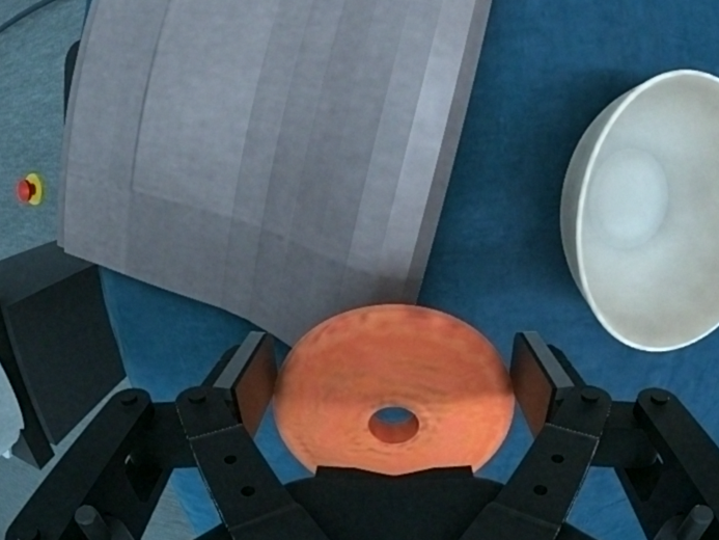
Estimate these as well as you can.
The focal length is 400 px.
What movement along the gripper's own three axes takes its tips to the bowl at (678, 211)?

Right: 15.2cm / up: 4.2cm / forward: 5.0cm

